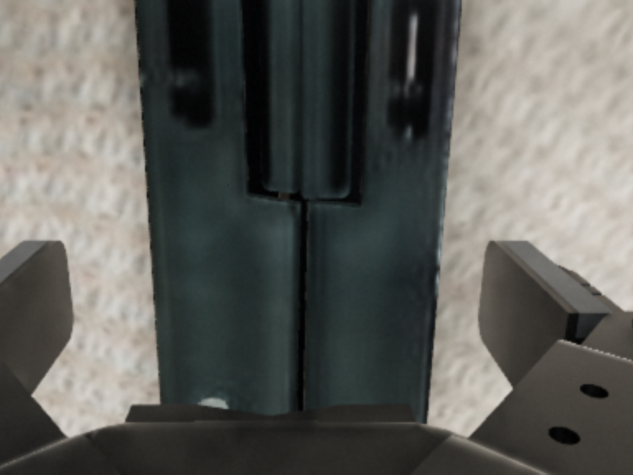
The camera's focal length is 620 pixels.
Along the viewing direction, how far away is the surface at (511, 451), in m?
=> I'd estimate 0.051 meters.
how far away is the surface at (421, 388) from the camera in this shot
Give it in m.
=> Maybe 0.142 meters.
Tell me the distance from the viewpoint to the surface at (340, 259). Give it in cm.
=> Roughly 13.2 centimeters from the viewpoint.
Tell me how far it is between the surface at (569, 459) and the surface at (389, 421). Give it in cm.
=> Estimated: 2.0 centimeters.
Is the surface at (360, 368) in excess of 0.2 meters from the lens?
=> No
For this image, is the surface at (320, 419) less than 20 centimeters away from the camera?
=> Yes
